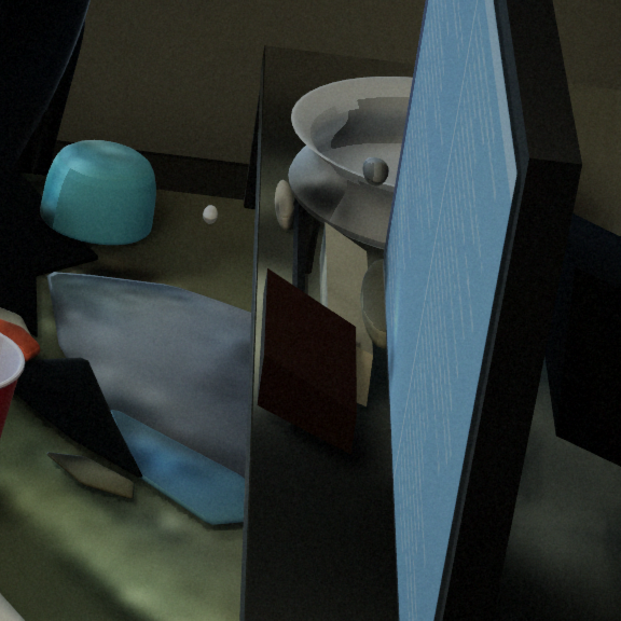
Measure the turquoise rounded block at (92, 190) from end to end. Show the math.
Actual span ≈ 9.2 cm
Edge pixels: (45, 181), (155, 203)
Span in the image = sqrt((155 - 45)^2 + (203 - 181)^2) = 112 px
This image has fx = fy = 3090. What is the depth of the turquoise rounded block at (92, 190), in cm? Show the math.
Distance = focal length * actual span / span in the image = 3090 * 9.2 / 112 = 253.8 cm
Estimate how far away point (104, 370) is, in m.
2.326
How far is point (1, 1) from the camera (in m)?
2.651
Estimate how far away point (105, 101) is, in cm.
440.1
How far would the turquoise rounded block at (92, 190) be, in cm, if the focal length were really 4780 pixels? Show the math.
Distance = focal length * actual span / span in the image = 4780 * 9.2 / 112 = 392.6 cm
